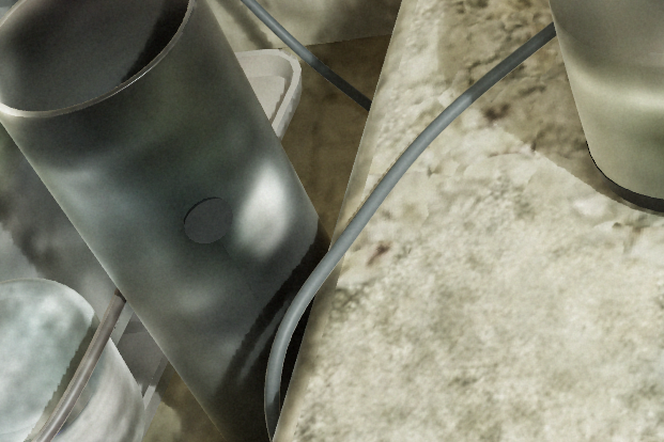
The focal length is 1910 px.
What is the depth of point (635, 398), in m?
0.597
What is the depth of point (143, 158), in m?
0.664
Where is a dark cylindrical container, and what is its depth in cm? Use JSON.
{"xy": [74, 62], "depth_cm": 73.0}
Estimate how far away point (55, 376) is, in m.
0.755
